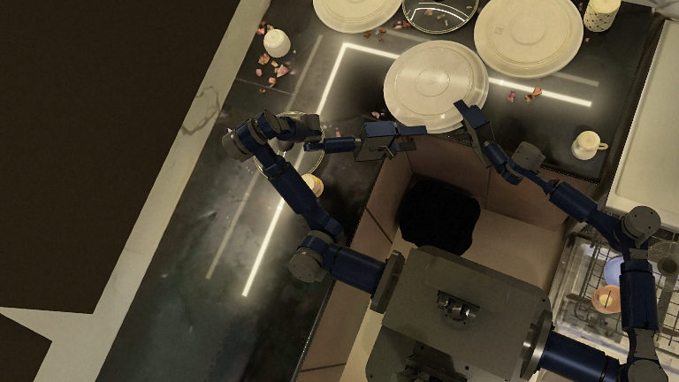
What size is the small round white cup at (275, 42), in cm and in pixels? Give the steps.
Real span ≈ 8.7 cm
Edge pixels: (265, 35), (288, 51)
Span in pixels = √((288 − 265)² + (51 − 35)²) = 28 px
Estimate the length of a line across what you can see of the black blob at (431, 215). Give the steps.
Real span ≈ 29.4 cm
Edge pixels: (403, 207), (473, 229)
Span in pixels = √((473 − 403)² + (229 − 207)²) = 73 px
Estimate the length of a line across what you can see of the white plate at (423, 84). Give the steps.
Real span ≈ 30.3 cm
Edge pixels: (383, 84), (485, 84)
Span in pixels = 485 − 383 = 102 px
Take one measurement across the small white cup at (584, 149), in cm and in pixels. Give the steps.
Real span ≈ 8.1 cm
Edge pixels: (577, 157), (598, 136)
Span in pixels = √((598 − 577)² + (157 − 136)²) = 30 px
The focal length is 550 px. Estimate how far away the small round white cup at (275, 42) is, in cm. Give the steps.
Depth = focal length × real span ÷ span in pixels = 550 × 8.7 ÷ 28 = 170.9 cm
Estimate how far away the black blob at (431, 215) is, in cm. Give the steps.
Depth = focal length × real span ÷ span in pixels = 550 × 29.4 ÷ 73 = 221.5 cm
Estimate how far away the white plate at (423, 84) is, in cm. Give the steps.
Depth = focal length × real span ÷ span in pixels = 550 × 30.3 ÷ 102 = 163.4 cm
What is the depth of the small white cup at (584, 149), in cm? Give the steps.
Depth = focal length × real span ÷ span in pixels = 550 × 8.1 ÷ 30 = 148.5 cm
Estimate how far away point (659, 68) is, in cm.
153.9
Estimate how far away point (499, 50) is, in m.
1.625
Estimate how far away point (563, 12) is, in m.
1.611
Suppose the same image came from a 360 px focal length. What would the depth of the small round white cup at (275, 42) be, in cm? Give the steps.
Depth = focal length × real span ÷ span in pixels = 360 × 8.7 ÷ 28 = 111.9 cm
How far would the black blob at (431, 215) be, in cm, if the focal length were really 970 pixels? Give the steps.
Depth = focal length × real span ÷ span in pixels = 970 × 29.4 ÷ 73 = 390.7 cm
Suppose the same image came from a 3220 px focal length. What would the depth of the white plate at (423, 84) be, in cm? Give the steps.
Depth = focal length × real span ÷ span in pixels = 3220 × 30.3 ÷ 102 = 956.5 cm
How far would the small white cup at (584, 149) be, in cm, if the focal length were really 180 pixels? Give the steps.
Depth = focal length × real span ÷ span in pixels = 180 × 8.1 ÷ 30 = 48.6 cm
